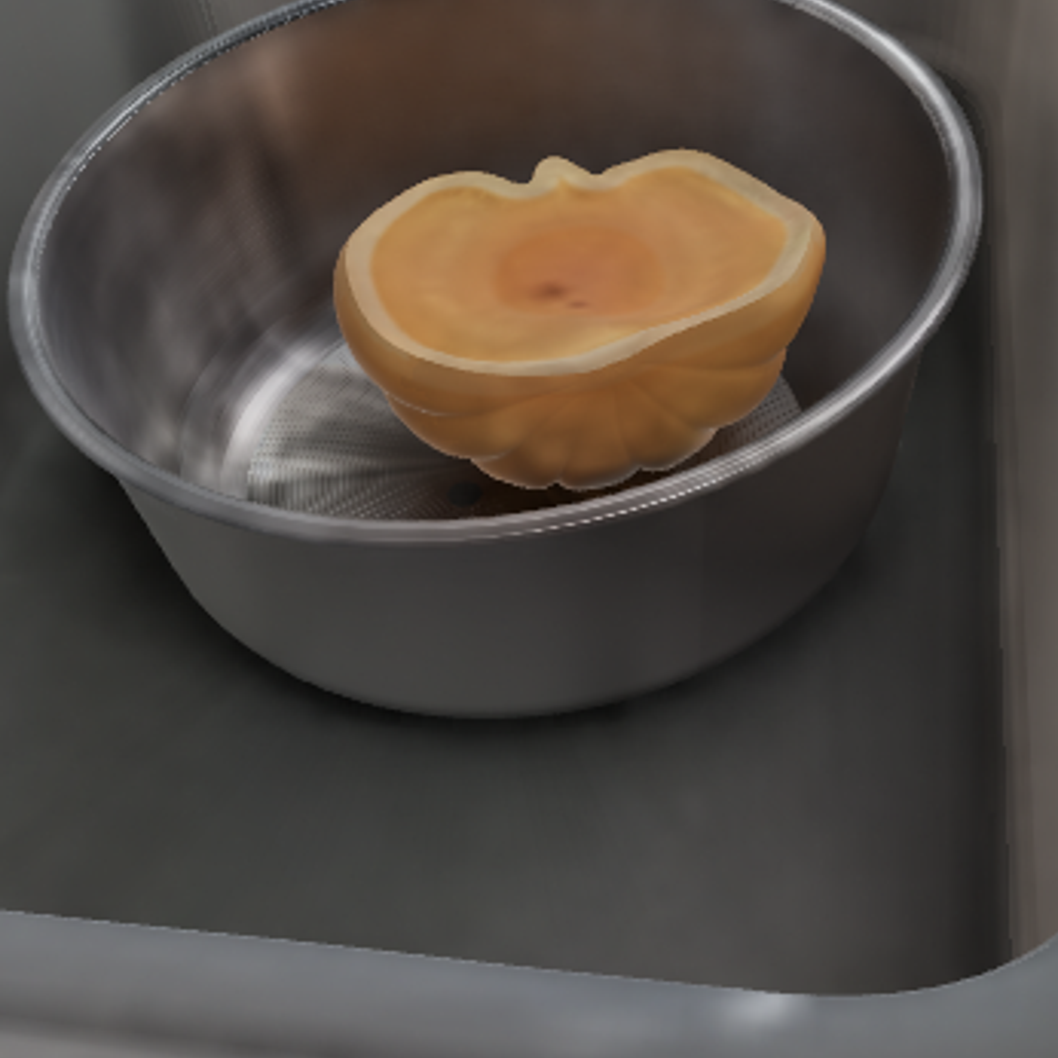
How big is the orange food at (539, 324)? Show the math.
True span ≈ 5.7 cm
Endpoints: (342, 335), (806, 310)
Span in pixels = √((806 - 342)² + (335 - 310)²) = 465 px
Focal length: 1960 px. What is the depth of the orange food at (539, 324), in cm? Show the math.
Depth = focal length × true span / span in pixels = 1960 × 5.7 / 465 = 24.0 cm
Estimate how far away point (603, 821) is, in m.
0.228
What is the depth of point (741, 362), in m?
0.240
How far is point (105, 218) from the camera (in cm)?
27.4
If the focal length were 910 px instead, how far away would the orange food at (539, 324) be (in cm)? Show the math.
Depth = focal length × true span / span in pixels = 910 × 5.7 / 465 = 11.2 cm
